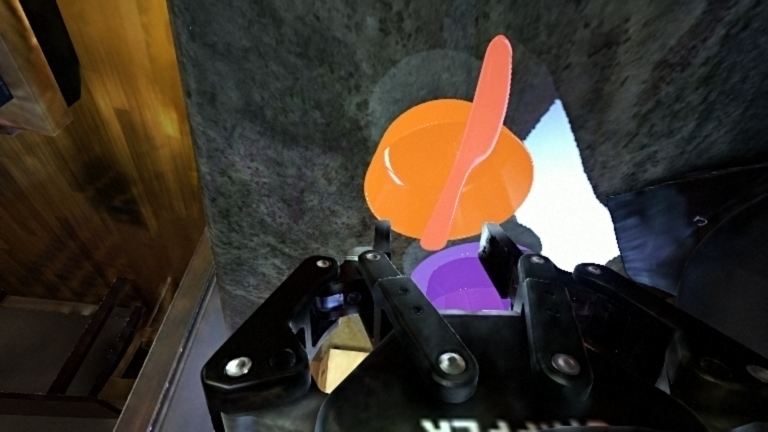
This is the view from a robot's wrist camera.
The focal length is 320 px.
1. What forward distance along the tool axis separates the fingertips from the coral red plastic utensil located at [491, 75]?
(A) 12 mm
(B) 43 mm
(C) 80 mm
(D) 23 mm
(D) 23 mm
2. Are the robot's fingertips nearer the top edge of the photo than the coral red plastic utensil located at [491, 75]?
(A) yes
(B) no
(B) no
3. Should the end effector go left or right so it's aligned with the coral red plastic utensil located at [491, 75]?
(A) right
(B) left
(A) right
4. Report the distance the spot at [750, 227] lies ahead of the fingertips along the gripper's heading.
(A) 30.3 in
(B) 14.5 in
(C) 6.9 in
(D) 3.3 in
(D) 3.3 in
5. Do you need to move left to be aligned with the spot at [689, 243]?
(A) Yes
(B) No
(B) No
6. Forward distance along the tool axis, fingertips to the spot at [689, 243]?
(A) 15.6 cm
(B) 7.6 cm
(A) 15.6 cm
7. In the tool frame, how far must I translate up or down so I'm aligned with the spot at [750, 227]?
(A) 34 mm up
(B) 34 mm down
(B) 34 mm down
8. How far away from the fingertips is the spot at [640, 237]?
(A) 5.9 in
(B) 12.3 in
(B) 12.3 in
